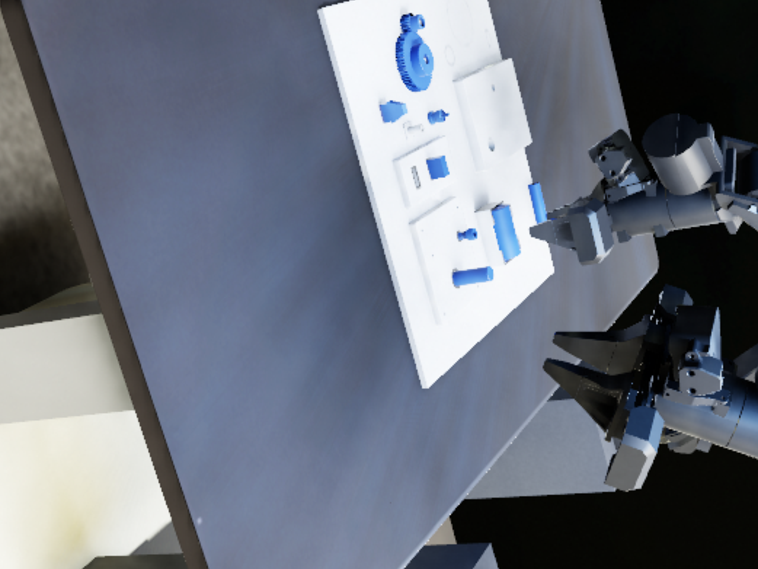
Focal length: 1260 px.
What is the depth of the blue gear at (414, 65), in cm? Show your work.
Actual size ≈ 6.4 cm
Edge pixels: (410, 30), (418, 91)
Size in the image = √((418 − 410)² + (91 − 30)²) = 62 px
Depth = focal length × actual size ÷ size in the image = 1260 × 6.4 ÷ 62 = 130.1 cm
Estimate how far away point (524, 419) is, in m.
1.47
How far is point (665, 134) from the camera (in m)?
1.24
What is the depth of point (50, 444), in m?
1.58
